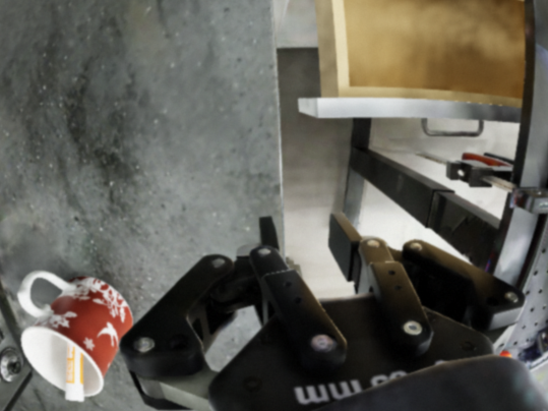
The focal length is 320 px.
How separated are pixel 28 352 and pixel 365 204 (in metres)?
1.156

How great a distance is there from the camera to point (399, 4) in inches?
14.10

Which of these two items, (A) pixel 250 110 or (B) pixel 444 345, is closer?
(B) pixel 444 345

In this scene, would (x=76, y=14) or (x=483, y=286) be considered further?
(x=76, y=14)

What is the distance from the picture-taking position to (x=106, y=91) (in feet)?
0.771

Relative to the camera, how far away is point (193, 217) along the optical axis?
27.6 centimetres

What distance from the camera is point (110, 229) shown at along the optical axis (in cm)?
27.7

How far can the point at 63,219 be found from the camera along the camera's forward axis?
27.2cm

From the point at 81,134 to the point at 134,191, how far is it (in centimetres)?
7.4

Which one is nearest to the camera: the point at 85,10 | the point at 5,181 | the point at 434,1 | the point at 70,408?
the point at 85,10

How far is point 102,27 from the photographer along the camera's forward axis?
0.216m

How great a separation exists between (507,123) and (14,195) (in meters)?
1.596

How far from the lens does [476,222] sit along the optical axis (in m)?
0.400

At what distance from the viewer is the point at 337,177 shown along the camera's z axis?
45.70 inches

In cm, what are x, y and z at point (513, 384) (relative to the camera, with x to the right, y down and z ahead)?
(3.9, 2.8, 3.5)

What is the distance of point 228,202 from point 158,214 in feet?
0.217

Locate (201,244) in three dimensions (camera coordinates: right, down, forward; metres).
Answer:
(-0.066, 0.036, 0.285)
